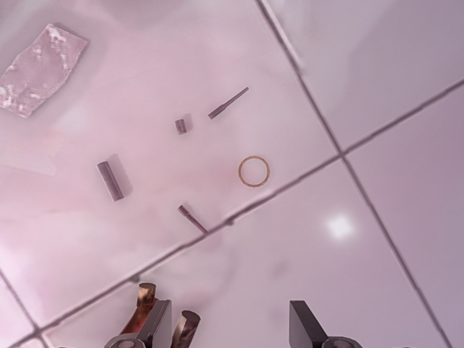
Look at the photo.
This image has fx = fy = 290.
- finger alignment to the short grey metal cylinder near (104, 172): Left by 10cm, up by 7cm.
- gripper advance to level with the small clear plastic bag near (22, 98): 10cm.
- the short grey metal cylinder near (104, 172) approach depth from the fingertips: 9cm.
